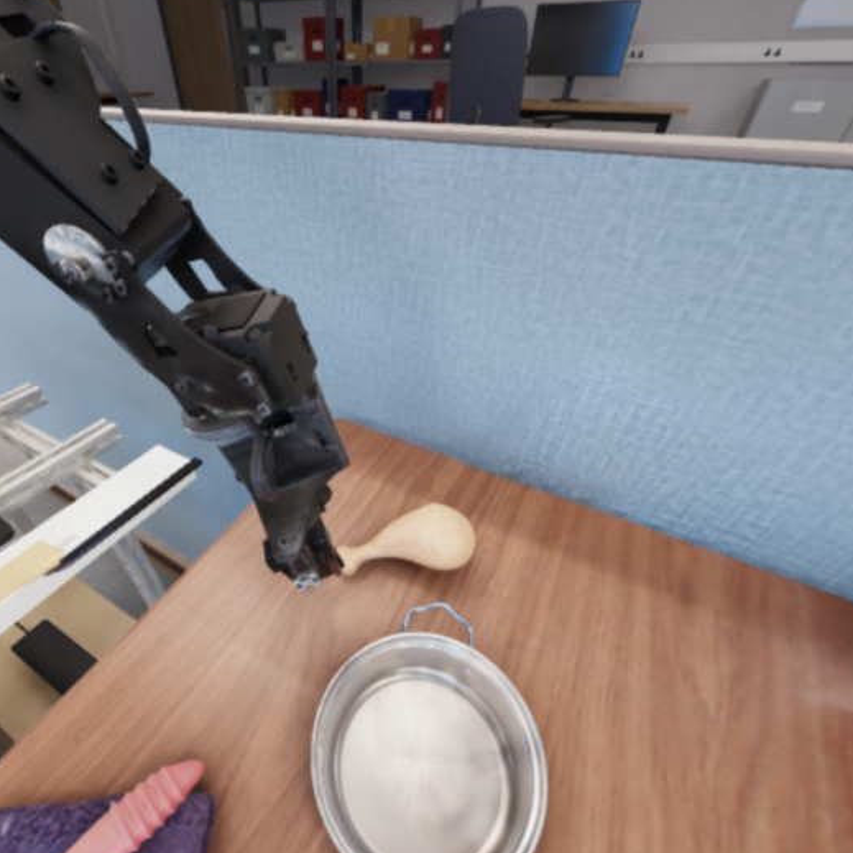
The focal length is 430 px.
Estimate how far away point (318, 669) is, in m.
0.238
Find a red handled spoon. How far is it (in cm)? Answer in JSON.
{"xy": [97, 847], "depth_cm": 16.1}
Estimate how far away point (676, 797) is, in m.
0.196
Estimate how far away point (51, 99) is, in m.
0.107
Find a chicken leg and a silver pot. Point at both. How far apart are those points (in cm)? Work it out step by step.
Chicken leg: pixel (434, 539), depth ≈ 26.4 cm
Silver pot: pixel (459, 778), depth ≈ 19.9 cm
Gap in the image plane ≈ 9.6 cm
Depth gap = 26.4 − 19.9 = 6.5 cm
Total distance = √(gap in the image plane² + depth gap²) = √(9.6² + 6.5²) = 11.6 cm
